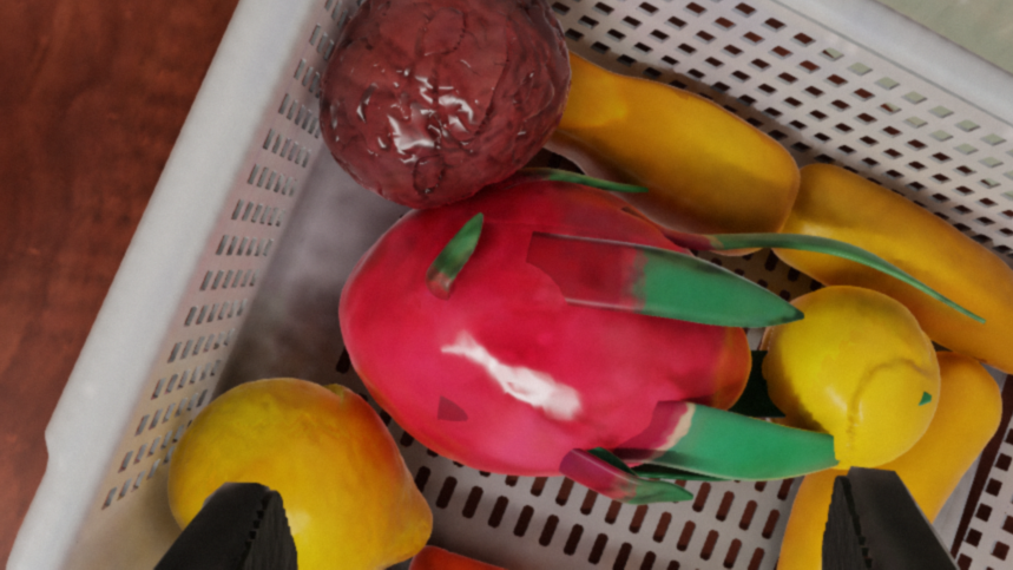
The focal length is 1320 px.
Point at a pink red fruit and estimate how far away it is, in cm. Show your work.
Location: (623, 388)
Edges: (618, 501), (680, 232)
Apparent span = √((680 - 618)² + (501 - 232)²) = 276 px
True span ≈ 8.2 cm
Distance from the camera = focal length × true span / apparent span = 1320 × 8.2 / 276 = 39.2 cm
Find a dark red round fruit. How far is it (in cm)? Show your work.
Location: (428, 60)
Edges: (335, 48), (560, 121)
Apparent span = √((560 - 335)² + (121 - 48)²) = 237 px
True span ≈ 6.9 cm
Distance from the camera = focal length × true span / apparent span = 1320 × 6.9 / 237 = 38.4 cm
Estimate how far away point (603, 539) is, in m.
0.481
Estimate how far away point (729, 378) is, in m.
0.406
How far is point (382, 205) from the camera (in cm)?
45.0
